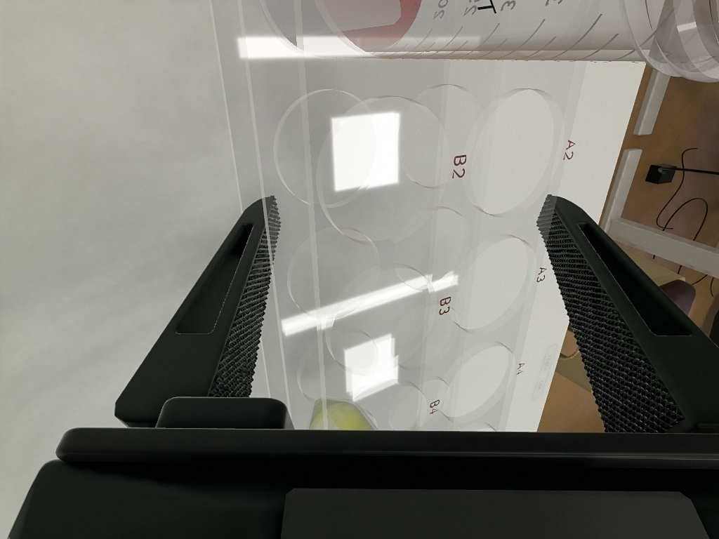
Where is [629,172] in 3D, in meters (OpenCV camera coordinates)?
(0.897, -0.321, 1.348)

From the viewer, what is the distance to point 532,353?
0.927 feet

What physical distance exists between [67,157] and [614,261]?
0.15 m

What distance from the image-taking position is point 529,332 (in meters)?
0.27

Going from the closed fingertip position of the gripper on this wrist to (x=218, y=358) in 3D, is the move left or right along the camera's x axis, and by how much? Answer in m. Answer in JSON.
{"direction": "left", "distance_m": 0.042}

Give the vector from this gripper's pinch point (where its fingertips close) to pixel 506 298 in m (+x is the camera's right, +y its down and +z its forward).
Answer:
(0.073, 0.036, 0.118)

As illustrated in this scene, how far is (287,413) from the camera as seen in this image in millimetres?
68

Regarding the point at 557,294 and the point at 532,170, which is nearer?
the point at 532,170

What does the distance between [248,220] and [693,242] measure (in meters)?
1.53

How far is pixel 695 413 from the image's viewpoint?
67 millimetres

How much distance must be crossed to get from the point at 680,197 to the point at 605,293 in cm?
197.0

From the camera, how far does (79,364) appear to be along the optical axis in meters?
0.14

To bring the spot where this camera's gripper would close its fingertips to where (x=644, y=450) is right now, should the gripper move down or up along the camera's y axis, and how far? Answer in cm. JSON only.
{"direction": "down", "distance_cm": 4.2}

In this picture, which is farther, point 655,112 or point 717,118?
point 717,118

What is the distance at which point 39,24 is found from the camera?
105mm

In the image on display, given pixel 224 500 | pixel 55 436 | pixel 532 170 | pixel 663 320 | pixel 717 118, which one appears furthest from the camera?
pixel 717 118

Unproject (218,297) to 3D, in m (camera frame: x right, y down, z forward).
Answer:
(-0.035, 0.007, 0.101)

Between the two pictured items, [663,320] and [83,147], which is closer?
[663,320]

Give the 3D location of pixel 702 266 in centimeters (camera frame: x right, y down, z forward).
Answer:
(100.6, -0.9, 119.0)

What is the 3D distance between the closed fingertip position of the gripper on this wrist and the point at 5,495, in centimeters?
18.4

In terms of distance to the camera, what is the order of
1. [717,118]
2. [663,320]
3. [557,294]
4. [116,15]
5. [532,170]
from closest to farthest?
[663,320] < [116,15] < [532,170] < [557,294] < [717,118]

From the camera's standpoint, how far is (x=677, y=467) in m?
0.06

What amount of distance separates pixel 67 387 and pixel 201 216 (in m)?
0.08

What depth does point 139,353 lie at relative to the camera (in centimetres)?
15.4

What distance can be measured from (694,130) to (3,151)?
194.0 cm

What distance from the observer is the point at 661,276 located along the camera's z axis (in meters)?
1.01

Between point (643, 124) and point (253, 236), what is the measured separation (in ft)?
5.10
